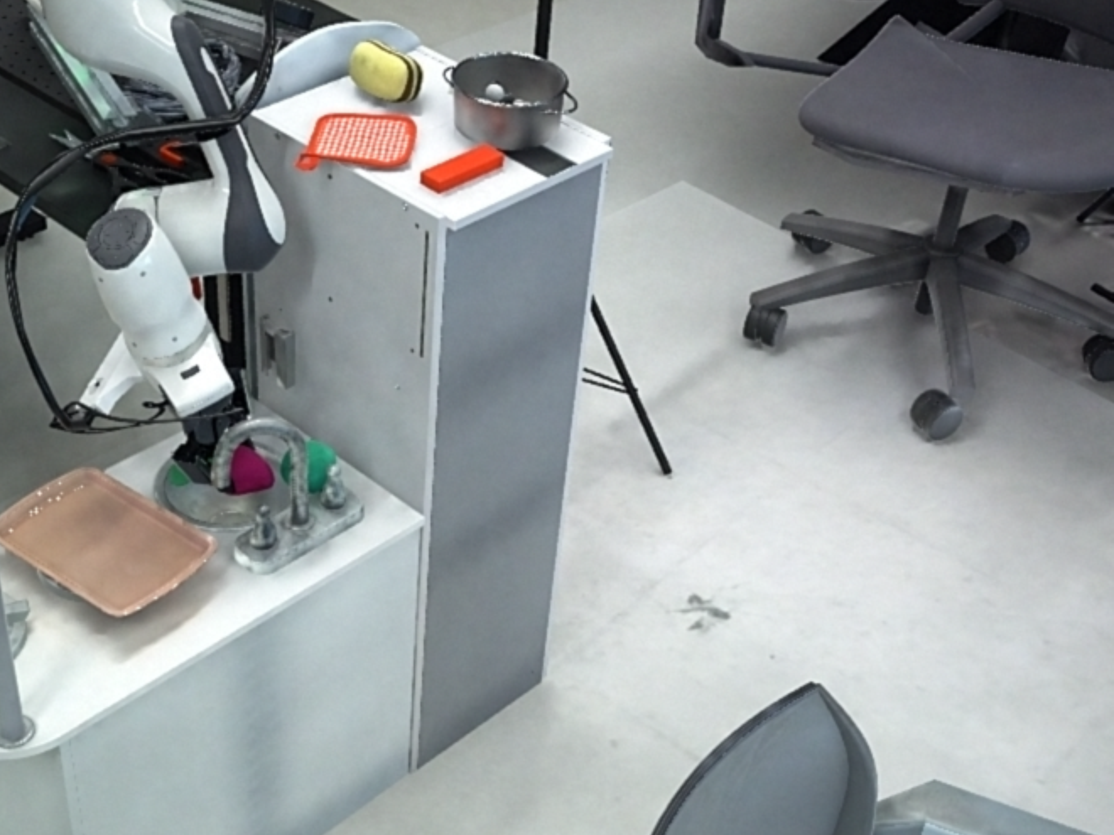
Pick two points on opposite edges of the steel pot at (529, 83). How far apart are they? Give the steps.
Physical size ≈ 12.1 cm
Endpoints: (454, 113), (568, 85)
Apparent size = √((568 − 454)² + (113 − 85)²) = 117 px
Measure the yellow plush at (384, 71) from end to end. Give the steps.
Physical size ≈ 8.4 cm
Endpoints: (351, 55), (420, 89)
Apparent size = √((420 − 351)² + (89 − 55)²) = 77 px
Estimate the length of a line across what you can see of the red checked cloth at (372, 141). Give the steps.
Physical size ≈ 10.8 cm
Endpoints: (309, 141), (414, 141)
Apparent size = 414 − 309 = 105 px
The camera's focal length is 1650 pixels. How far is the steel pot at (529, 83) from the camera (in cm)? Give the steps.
Distance from the camera = focal length × physical size / apparent size = 1650 × 12.1 / 117 = 170.6 cm
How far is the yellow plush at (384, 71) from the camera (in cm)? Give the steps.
Distance from the camera = focal length × physical size / apparent size = 1650 × 8.4 / 77 = 180.0 cm
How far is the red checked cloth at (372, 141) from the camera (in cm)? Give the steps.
Distance from the camera = focal length × physical size / apparent size = 1650 × 10.8 / 105 = 169.7 cm
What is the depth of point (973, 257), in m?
2.90
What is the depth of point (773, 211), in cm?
327.8
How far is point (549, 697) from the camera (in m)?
2.24
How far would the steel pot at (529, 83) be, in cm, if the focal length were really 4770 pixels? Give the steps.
Distance from the camera = focal length × physical size / apparent size = 4770 × 12.1 / 117 = 493.3 cm
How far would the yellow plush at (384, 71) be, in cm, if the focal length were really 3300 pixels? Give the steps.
Distance from the camera = focal length × physical size / apparent size = 3300 × 8.4 / 77 = 360.0 cm
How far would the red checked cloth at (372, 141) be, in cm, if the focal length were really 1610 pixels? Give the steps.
Distance from the camera = focal length × physical size / apparent size = 1610 × 10.8 / 105 = 165.6 cm
